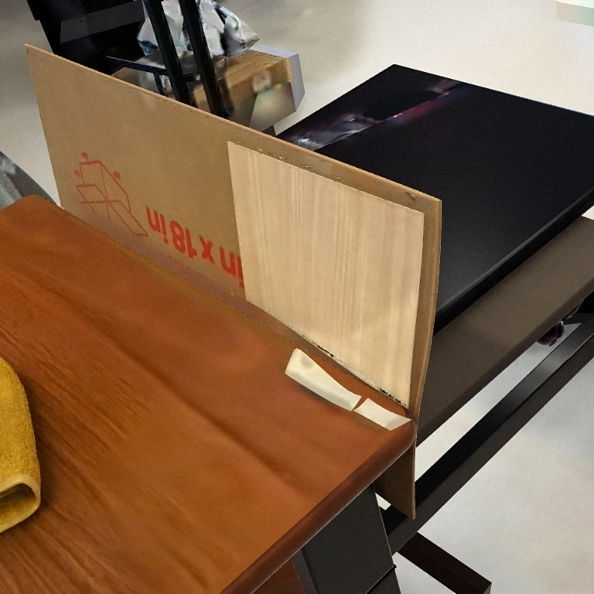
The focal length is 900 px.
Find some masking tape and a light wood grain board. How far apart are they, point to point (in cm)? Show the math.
Masking tape: at (303, 365), depth: about 70.3 cm
Light wood grain board: at (339, 246), depth: about 66.1 cm
Offset across the image: about 9.4 cm
Depth offset = 70.3 - 66.1 = 4.2 cm
Straight-line distance = sqrt(offset across the image^2 + depth offset^2) = sqrt(9.4^2 + 4.2^2) = 10.3 cm
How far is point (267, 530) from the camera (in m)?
0.60
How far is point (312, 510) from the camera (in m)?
0.60
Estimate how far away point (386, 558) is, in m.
0.76
